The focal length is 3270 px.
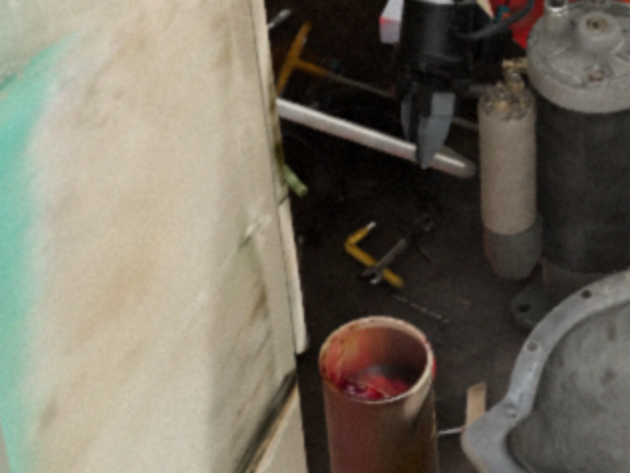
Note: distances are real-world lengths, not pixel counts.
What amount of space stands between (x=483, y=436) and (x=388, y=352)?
163mm

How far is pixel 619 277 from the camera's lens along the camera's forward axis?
3.202m

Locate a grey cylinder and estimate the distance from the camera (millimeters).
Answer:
(535, 146), 3204 millimeters

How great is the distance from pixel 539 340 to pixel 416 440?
0.153 metres

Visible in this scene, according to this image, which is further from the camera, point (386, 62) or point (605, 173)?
point (386, 62)

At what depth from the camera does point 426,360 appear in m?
3.165

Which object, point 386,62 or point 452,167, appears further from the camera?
point 386,62

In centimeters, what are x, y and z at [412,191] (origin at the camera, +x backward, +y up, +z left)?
(-355.2, 4.9, -10.6)

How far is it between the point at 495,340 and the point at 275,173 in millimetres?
535

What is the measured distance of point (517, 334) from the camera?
3.400 metres

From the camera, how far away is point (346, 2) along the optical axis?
376.6 centimetres

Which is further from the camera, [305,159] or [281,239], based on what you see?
[305,159]

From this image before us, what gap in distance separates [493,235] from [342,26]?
0.559m

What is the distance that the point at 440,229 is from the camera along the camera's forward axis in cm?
351.0

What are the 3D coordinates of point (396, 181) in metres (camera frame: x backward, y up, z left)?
(-3.559, 0.059, -0.089)

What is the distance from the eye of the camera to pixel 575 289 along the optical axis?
3.315 metres

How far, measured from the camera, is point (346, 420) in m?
3.129

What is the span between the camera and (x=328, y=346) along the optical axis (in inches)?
123.96
